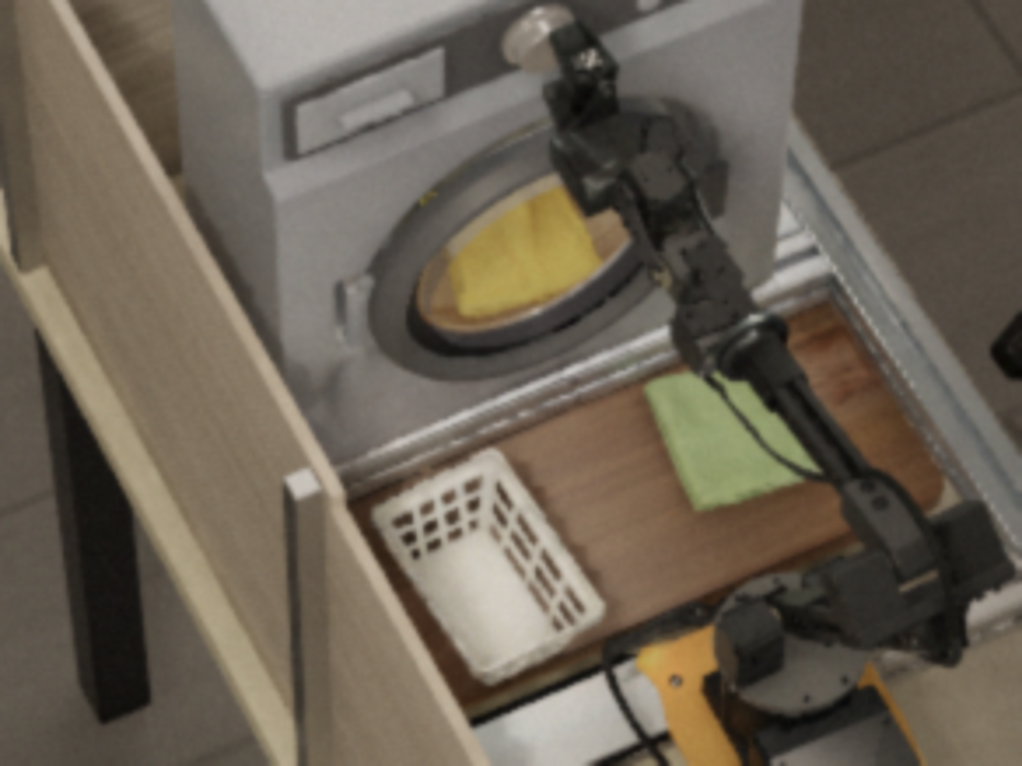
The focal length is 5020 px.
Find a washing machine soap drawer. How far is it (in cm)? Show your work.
Pixel: (414, 78)
Opposite edges: (297, 130), (443, 70)
Apparent size = √((443 − 297)² + (130 − 70)²) = 158 px
Actual size ≈ 10.1 cm
Depth = focal length × actual size ÷ apparent size = 5020 × 10.1 ÷ 158 = 320.9 cm
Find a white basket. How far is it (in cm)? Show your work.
Pixel: (474, 599)
Opposite edges: (427, 604), (548, 523)
Apparent size = √((548 − 427)² + (604 − 523)²) = 146 px
Actual size ≈ 10.2 cm
Depth = focal length × actual size ÷ apparent size = 5020 × 10.2 ÷ 146 = 350.7 cm
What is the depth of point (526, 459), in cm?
348.8
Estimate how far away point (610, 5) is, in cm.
317.5
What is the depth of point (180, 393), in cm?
346.4
